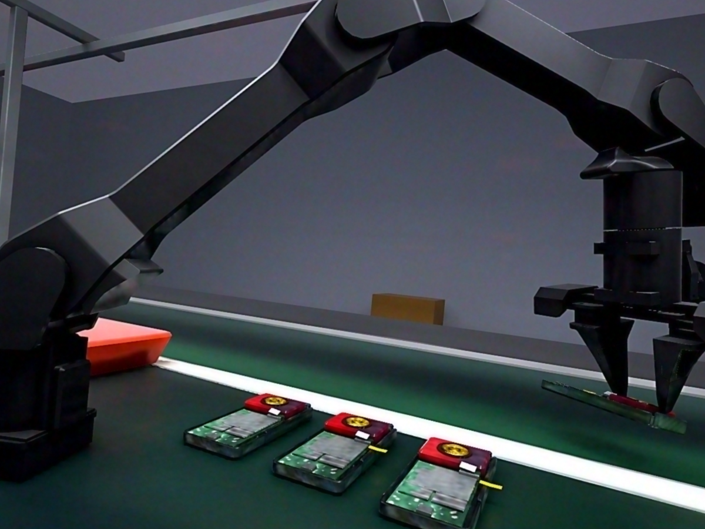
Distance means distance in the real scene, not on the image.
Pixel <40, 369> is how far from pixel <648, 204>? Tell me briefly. Close to 45.5 cm.
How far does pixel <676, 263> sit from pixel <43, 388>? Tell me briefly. That's roughly 47.0 cm.
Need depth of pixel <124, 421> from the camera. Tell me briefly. Approximately 36.3 cm.
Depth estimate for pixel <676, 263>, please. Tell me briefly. 34.3 cm.
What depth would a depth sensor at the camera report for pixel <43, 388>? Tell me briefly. The camera is 27.1 cm from pixel <43, 388>.
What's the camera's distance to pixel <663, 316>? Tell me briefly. It's about 33.9 cm away.
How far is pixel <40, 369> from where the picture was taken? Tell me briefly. Close to 27.1 cm.
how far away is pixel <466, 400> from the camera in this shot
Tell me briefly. Around 52.4 cm.
